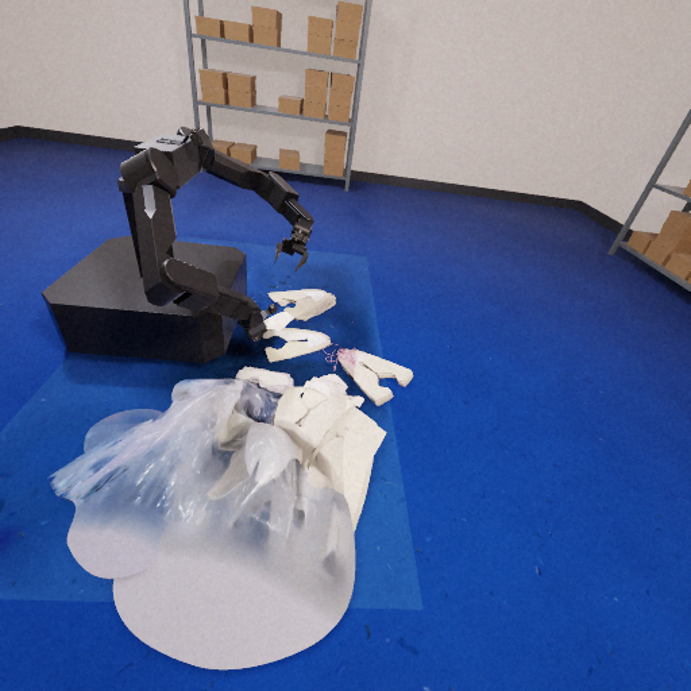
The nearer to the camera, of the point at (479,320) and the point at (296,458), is the point at (296,458).
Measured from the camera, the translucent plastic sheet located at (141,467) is 101.3cm away.
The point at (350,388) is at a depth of 148.3cm.
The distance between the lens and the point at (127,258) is 156.7cm.
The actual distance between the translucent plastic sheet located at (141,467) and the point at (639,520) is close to 148.1cm.
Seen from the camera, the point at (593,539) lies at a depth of 110.3cm.
